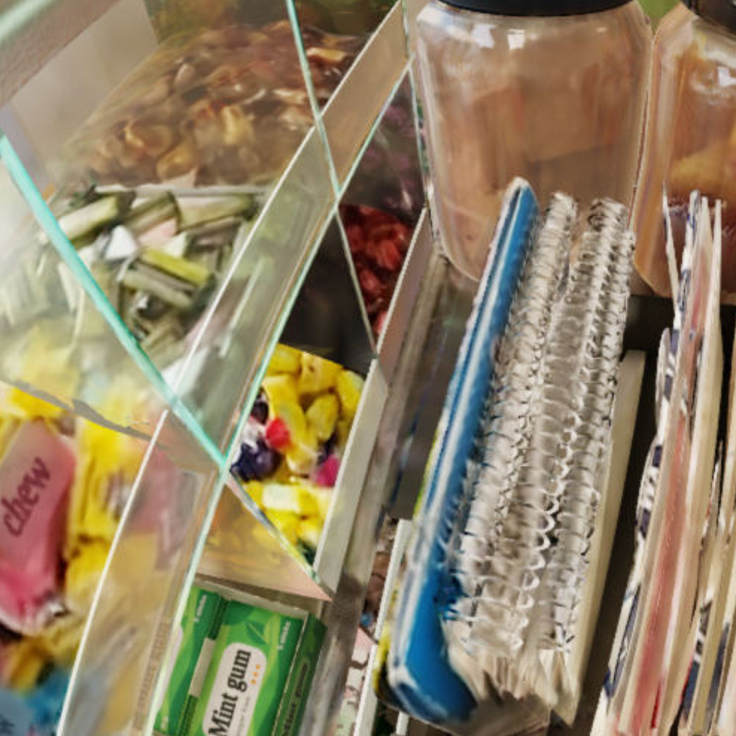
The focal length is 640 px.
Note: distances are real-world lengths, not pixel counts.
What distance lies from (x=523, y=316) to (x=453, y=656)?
12.4 cm

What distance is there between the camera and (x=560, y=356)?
214mm

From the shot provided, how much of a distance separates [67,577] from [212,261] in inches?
5.56

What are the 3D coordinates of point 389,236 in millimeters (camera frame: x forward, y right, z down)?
(434, 13, -90)

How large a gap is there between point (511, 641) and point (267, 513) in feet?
0.592

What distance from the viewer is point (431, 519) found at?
0.614 ft

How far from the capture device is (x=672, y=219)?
0.296 meters

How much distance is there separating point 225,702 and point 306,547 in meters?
0.091

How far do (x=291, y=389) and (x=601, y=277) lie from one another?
18.5 centimetres

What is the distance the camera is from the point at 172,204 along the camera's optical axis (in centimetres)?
28.5

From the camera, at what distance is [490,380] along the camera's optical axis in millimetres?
225

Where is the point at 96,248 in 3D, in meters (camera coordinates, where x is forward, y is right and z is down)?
(0.268, -0.122, -0.054)

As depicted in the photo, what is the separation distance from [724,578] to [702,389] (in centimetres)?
8.6

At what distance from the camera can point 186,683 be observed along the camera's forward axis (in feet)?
0.962

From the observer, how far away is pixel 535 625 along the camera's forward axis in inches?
7.15

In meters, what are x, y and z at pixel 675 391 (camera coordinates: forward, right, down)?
(0.198, 0.102, 0.007)

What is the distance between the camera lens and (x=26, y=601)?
0.478ft

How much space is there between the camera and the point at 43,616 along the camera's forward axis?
0.147 m
